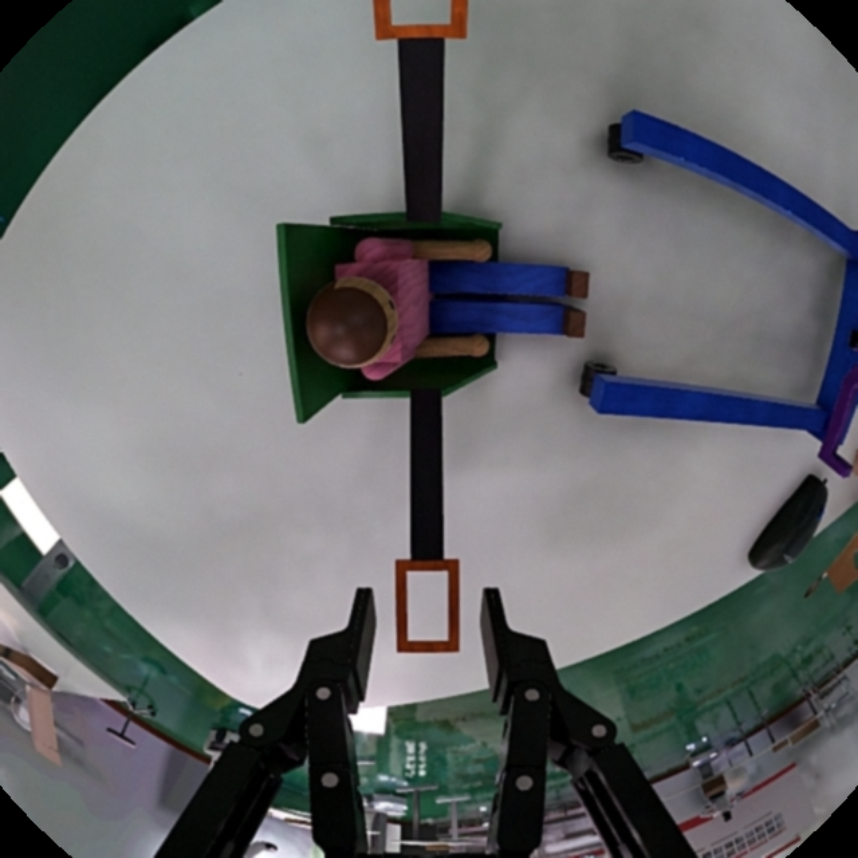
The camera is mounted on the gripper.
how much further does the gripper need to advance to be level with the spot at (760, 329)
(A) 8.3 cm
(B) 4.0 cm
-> (A) 8.3 cm
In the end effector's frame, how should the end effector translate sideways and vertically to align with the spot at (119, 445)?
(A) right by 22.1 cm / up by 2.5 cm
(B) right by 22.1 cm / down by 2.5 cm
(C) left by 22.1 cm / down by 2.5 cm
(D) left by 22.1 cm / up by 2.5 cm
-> (D) left by 22.1 cm / up by 2.5 cm
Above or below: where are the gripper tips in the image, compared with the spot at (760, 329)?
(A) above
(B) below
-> (B) below
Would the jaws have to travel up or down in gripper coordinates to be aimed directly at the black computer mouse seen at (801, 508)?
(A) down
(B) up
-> (A) down
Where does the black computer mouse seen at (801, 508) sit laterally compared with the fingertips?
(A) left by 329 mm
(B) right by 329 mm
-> (B) right by 329 mm
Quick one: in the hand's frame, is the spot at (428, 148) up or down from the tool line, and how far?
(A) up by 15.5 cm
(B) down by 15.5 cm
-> (A) up by 15.5 cm
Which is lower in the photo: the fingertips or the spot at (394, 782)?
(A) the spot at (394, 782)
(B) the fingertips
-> (A) the spot at (394, 782)
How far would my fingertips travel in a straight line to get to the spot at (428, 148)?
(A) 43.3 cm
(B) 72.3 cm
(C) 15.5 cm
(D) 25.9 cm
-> (C) 15.5 cm
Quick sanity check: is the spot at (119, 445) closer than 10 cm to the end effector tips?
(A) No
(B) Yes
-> (A) No
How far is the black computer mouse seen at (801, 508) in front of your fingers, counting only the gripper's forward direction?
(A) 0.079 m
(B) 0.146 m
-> (A) 0.079 m
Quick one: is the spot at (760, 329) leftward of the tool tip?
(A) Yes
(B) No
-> (B) No
